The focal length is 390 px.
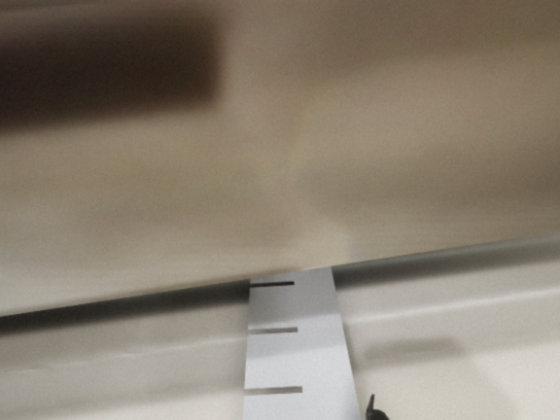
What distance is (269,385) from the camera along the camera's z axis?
10.4 centimetres

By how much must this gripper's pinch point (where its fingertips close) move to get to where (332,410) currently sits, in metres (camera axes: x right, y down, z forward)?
(0.007, -0.004, 0.003)

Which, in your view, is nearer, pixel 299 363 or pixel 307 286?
pixel 299 363

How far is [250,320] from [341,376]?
0.109 ft

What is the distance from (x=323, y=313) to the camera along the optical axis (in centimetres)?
12.4

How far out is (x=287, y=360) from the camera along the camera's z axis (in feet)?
0.362

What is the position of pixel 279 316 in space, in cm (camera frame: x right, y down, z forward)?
(0.0, 3.4, 12.4)

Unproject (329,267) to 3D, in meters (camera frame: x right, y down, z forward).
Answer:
(0.018, 0.021, 0.141)

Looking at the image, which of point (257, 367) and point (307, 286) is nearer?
point (257, 367)

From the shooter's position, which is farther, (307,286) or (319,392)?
(307,286)

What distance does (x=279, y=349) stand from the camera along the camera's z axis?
0.372ft

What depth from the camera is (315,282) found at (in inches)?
5.32

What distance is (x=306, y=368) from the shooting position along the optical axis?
108mm

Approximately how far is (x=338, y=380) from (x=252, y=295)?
0.041 meters

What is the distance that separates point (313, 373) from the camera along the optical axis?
0.106 m

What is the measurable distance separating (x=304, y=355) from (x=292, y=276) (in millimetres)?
32

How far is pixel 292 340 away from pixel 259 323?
1.2 centimetres

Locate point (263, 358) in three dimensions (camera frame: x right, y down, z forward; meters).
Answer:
(-0.005, 0.043, 0.111)

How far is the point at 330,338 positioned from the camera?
11.6 centimetres

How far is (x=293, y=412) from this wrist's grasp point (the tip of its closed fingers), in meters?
0.005

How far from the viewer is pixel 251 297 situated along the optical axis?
131mm
